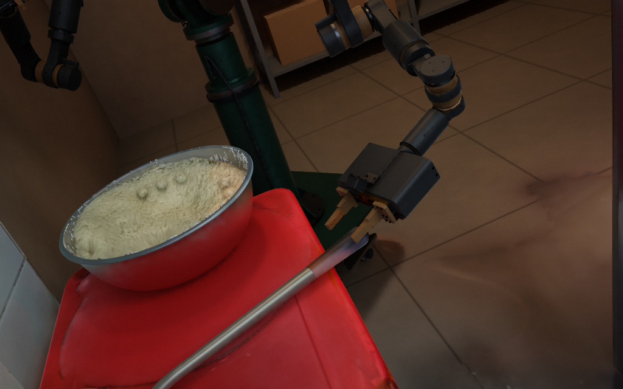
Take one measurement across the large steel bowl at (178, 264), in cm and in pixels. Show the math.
Actual size ≈ 29.1 cm
Edges: (80, 263), (251, 181)
Size in the image = sqrt((251 - 80)^2 + (263 - 181)^2) = 190 px
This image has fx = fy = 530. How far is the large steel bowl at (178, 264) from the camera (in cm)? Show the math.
Distance = focal length * actual size / size in the image = 530 * 29.1 / 190 = 81.2 cm
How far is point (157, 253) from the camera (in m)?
0.790
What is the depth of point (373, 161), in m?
0.847
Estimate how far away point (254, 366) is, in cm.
69.0
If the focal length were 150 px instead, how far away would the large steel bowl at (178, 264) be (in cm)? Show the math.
Distance = focal length * actual size / size in the image = 150 * 29.1 / 190 = 23.0 cm
